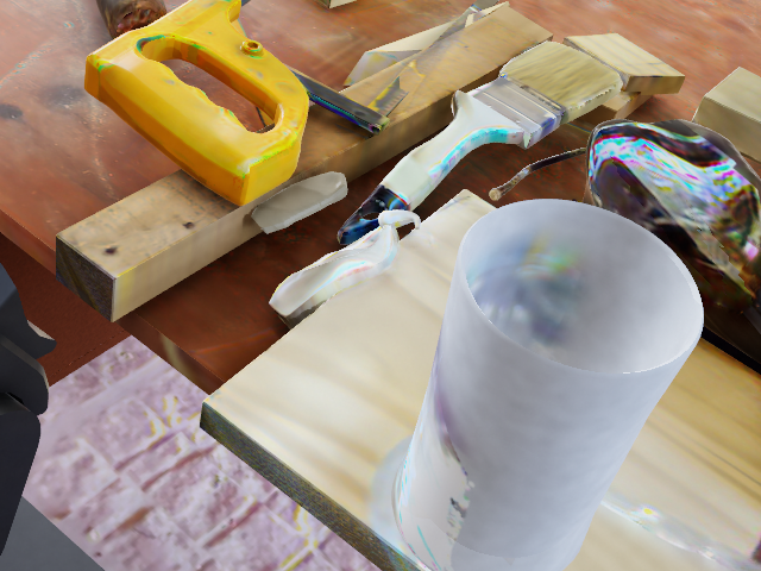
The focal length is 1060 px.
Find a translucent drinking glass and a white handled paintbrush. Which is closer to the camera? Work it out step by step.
Translucent drinking glass: at (469, 490), depth ≈ 34.5 cm
White handled paintbrush: at (541, 91), depth ≈ 61.3 cm
Depths: 34.5 < 61.3
Closer: translucent drinking glass
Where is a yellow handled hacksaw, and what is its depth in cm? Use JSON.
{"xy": [215, 155], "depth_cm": 48.1}
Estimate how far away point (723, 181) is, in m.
0.512
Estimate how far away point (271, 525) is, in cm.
140.3
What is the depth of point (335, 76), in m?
0.646
